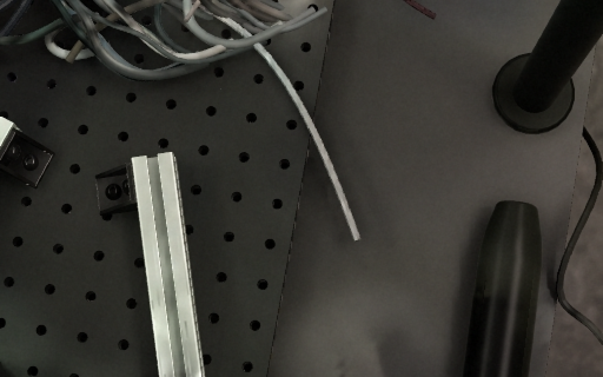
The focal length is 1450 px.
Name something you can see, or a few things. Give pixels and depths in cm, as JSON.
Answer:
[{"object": "dark cylinder", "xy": [503, 305], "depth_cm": 85.4}]

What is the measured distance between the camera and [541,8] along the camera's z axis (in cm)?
92.7

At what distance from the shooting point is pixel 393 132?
35.97 inches

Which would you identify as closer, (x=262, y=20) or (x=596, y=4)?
(x=596, y=4)

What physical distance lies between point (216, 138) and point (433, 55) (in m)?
0.15

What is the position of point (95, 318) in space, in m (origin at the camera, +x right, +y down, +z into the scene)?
(-0.125, 0.079, 0.879)

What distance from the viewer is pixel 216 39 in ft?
2.95

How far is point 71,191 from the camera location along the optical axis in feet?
2.93

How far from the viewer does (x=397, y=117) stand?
915mm

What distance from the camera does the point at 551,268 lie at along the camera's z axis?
89.7 centimetres

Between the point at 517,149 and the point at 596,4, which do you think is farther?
the point at 517,149

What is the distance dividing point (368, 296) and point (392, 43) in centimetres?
16.3

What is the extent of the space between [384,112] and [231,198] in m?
0.11

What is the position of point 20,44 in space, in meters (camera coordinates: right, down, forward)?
(-0.177, -0.091, 0.911)

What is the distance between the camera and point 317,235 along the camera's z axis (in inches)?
35.54

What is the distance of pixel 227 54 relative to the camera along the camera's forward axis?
0.90 metres

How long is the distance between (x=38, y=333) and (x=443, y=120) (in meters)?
0.28

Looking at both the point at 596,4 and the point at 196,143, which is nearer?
the point at 596,4
